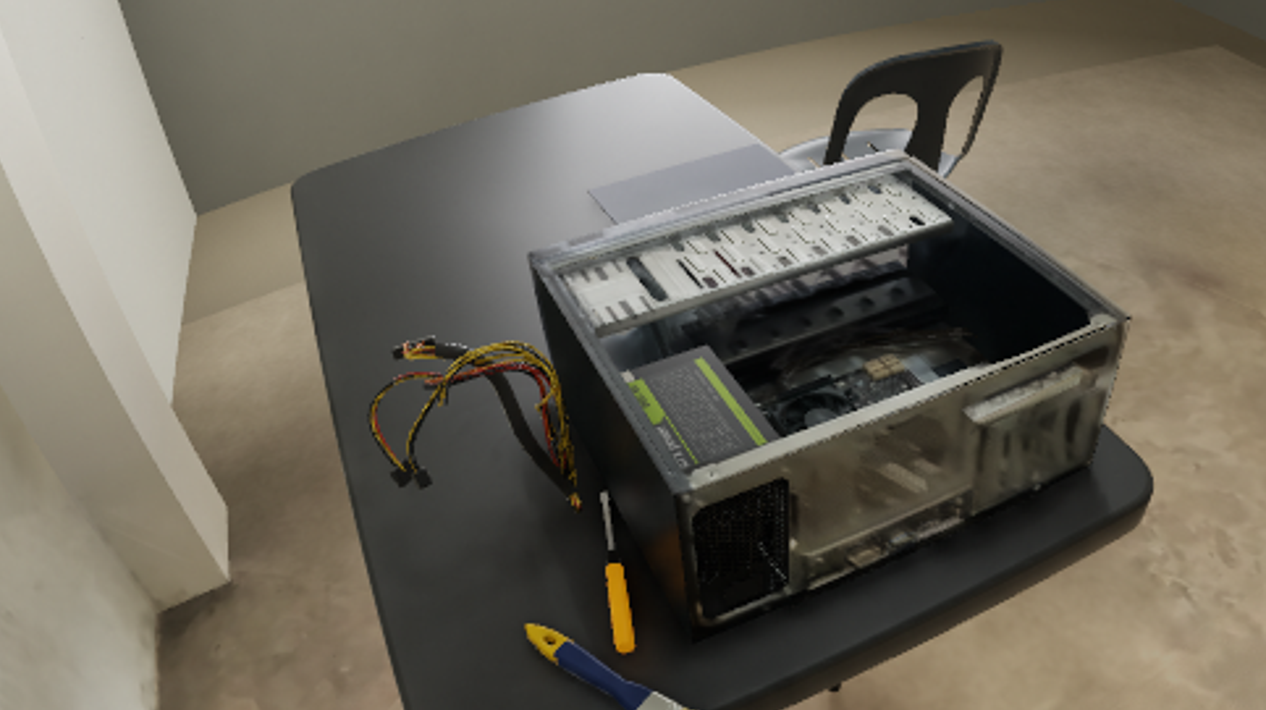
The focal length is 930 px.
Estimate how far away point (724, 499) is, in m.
0.653
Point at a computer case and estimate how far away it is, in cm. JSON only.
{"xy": [871, 436], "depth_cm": 65.3}
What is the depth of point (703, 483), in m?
0.619
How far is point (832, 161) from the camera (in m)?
1.713
